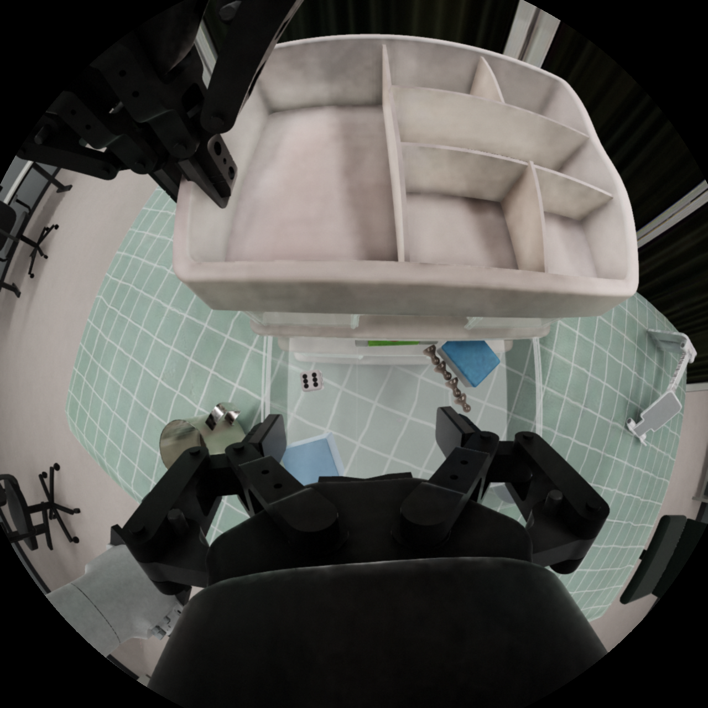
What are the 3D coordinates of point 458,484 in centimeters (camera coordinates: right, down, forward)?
(2.9, 3.6, 6.4)

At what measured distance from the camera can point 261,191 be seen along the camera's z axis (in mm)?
117

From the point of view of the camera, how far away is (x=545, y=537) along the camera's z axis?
0.05 m

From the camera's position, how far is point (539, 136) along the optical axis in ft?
0.30

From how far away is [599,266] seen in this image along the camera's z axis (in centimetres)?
9.8

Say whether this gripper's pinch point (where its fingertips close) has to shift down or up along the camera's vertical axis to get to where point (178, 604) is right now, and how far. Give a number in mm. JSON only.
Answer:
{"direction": "down", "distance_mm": 355}

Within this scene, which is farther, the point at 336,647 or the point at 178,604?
the point at 178,604

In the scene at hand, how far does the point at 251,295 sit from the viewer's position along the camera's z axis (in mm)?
99

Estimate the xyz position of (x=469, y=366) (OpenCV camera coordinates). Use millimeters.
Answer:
(89, 10, 196)

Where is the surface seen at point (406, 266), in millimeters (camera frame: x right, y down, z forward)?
(17, -29, 85)

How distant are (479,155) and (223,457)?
0.538ft

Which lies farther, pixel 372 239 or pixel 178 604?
pixel 178 604

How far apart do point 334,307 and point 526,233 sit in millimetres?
91

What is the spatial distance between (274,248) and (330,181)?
0.05 m

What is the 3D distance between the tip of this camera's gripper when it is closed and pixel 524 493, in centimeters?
9.4

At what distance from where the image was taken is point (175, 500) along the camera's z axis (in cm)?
6.2

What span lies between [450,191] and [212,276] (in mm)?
113

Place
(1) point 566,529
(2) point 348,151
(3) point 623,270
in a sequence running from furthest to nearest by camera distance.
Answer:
(2) point 348,151
(3) point 623,270
(1) point 566,529

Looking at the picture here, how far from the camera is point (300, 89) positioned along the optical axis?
11.3 centimetres

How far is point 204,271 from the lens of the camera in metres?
0.09

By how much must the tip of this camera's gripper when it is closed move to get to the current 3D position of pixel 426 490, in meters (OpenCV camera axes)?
(0.015, -0.005, -0.090)

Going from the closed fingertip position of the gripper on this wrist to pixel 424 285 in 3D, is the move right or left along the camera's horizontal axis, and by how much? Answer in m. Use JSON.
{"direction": "right", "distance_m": 0.020}

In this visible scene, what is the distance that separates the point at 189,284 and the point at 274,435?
0.08m

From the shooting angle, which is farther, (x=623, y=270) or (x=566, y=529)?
(x=623, y=270)

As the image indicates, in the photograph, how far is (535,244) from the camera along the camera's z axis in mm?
89

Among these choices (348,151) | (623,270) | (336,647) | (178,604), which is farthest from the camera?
(178,604)

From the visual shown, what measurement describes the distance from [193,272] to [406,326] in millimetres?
124
